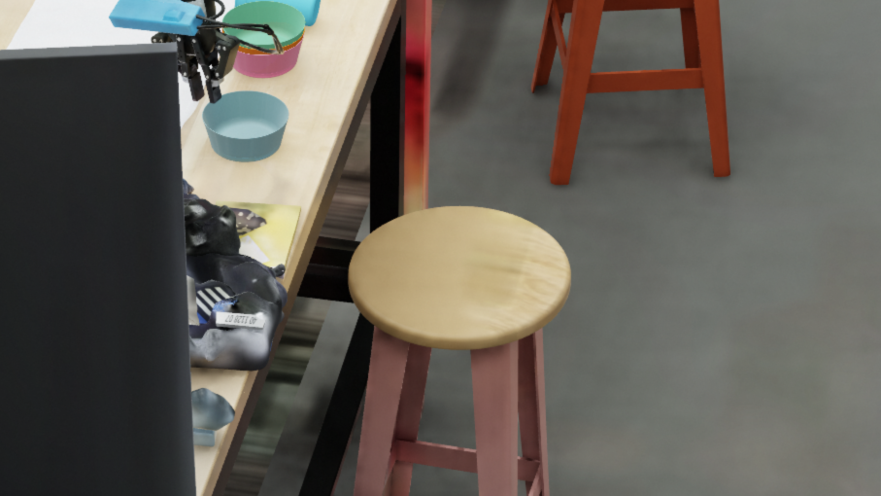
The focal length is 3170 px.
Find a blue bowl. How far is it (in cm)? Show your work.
Position in the image: (238, 114)
Edges: (205, 126), (285, 126)
Apparent span = 285 - 205 = 80 px
Real span: about 11.0 cm
Distance = focal length * real span / apparent span = 3170 * 11.0 / 80 = 435.9 cm
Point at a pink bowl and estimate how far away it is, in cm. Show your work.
Position in the image: (248, 64)
Edges: (235, 69), (298, 53)
Apparent span = sqrt((298 - 235)^2 + (69 - 53)^2) = 65 px
Real span: about 9.4 cm
Distance = focal length * real span / apparent span = 3170 * 9.4 / 65 = 458.4 cm
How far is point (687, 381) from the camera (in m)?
5.60
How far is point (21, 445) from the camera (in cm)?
325.0
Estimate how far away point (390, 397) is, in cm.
477.7
